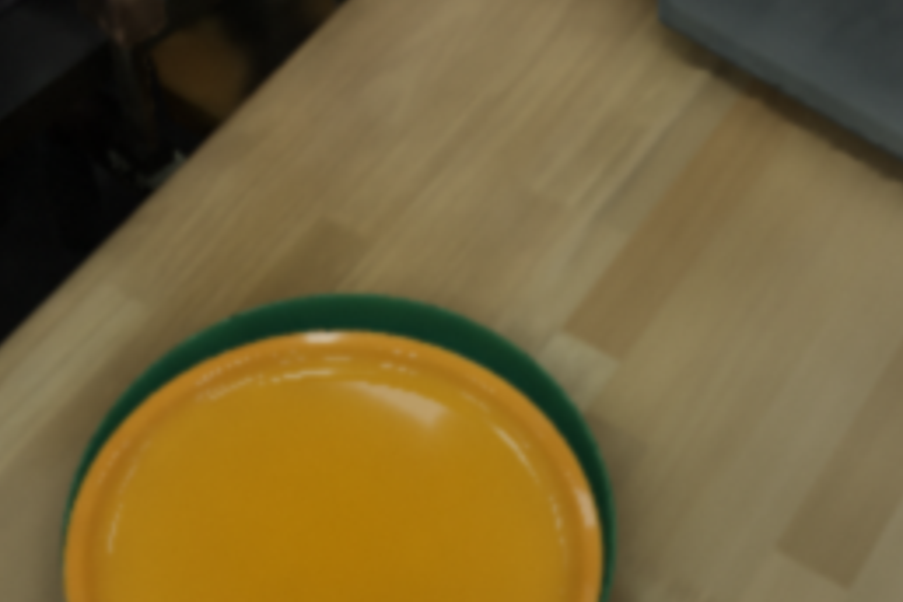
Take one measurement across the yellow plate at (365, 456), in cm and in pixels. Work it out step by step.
True size: about 17.8 cm
Edges: (63, 554), (601, 530)
Size in pixels = sqrt((601 - 63)^2 + (554 - 530)^2) = 539 px
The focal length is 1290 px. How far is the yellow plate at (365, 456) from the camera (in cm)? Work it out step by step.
Depth = focal length * true size / size in pixels = 1290 * 17.8 / 539 = 42.6 cm
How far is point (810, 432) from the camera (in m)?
0.460
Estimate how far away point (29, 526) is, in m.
0.462
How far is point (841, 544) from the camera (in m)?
0.437
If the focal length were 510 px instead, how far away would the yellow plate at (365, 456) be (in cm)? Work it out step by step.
Depth = focal length * true size / size in pixels = 510 * 17.8 / 539 = 16.8 cm
